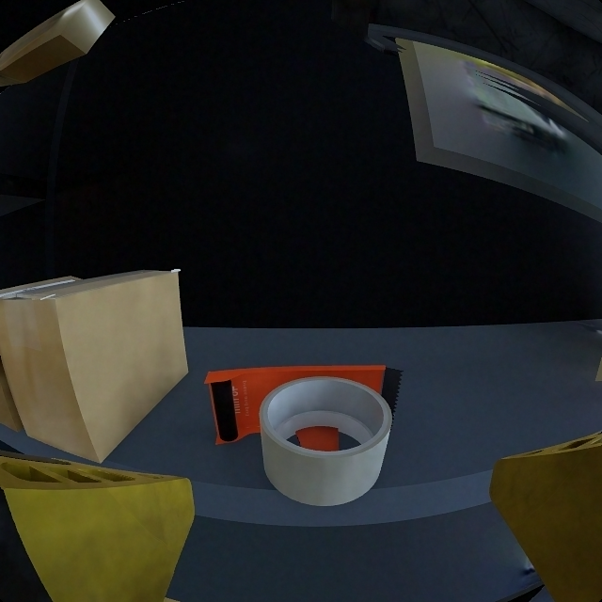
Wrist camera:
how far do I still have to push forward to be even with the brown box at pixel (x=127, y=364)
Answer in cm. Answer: The brown box at pixel (x=127, y=364): 15.0cm.
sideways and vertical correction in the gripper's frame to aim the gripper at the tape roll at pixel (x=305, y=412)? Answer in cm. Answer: Shift 1.2cm left and 1.2cm down.
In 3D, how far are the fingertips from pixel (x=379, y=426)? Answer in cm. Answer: approx 12.1cm
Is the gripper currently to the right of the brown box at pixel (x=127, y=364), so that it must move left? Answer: yes
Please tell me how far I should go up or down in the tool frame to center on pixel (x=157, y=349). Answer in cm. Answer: Move 3.3cm up.
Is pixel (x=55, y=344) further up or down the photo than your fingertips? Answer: In the photo, pixel (x=55, y=344) appears further up.
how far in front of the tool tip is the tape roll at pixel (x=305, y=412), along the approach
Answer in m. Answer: Roughly 0.154m ahead of the tips.
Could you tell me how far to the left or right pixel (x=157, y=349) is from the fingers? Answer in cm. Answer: Close to 16.4cm left.
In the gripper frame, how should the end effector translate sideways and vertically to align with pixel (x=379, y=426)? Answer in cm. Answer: You'd move 3.8cm right and 1.3cm down.
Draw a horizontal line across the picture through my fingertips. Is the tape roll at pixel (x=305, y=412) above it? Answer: Yes.
